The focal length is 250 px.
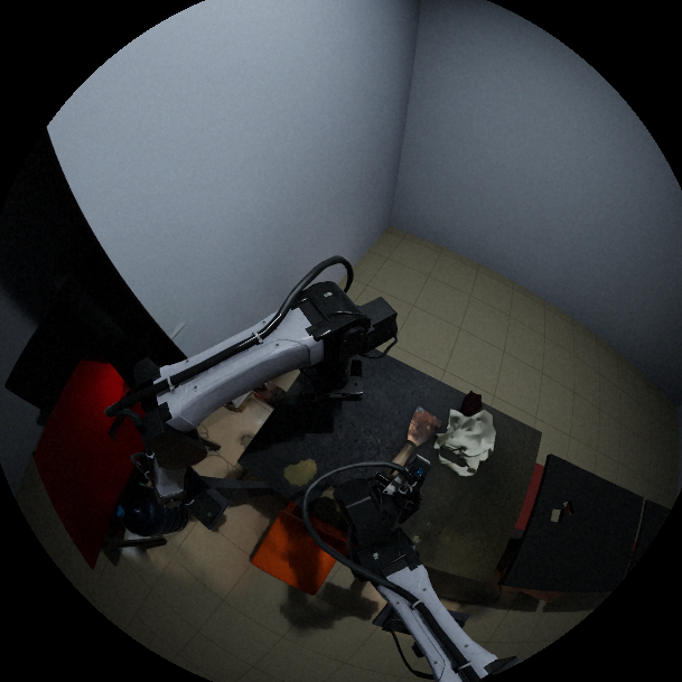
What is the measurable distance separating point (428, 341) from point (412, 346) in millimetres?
132

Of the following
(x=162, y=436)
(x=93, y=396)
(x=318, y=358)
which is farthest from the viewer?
(x=93, y=396)

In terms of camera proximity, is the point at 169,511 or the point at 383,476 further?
the point at 169,511

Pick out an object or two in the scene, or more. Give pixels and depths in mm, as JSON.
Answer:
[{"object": "rusty metal scraper", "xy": [418, 428], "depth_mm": 572}, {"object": "off-white cloth rag", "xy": [469, 437], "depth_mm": 539}]

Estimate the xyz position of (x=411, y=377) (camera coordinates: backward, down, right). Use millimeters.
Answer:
(-652, 99, 188)

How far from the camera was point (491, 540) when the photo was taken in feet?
1.338

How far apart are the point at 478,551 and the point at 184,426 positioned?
26.53 inches

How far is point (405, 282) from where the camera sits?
79.15 inches

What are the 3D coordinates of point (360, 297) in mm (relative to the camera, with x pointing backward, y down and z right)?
(-1919, -335, 146)

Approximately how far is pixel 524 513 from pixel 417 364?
3.982 feet

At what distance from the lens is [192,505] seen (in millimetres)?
441

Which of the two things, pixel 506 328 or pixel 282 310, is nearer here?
pixel 282 310

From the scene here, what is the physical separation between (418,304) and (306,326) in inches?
69.95

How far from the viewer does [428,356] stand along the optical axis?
64.81 inches

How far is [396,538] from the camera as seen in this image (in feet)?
0.849

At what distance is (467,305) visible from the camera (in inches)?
74.61

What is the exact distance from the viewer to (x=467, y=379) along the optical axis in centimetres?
155.2

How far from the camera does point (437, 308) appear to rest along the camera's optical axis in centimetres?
186.9
